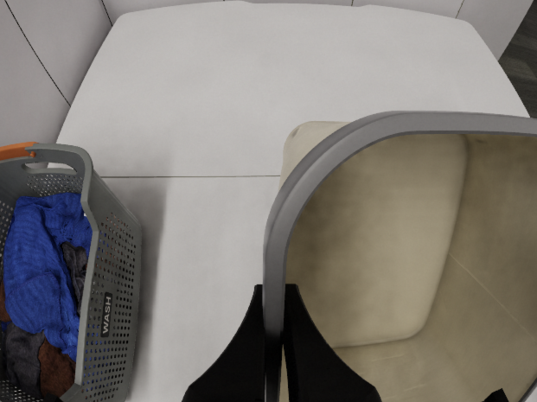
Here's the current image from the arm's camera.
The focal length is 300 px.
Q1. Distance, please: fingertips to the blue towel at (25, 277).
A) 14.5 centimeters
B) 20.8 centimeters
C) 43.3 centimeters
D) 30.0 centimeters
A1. C

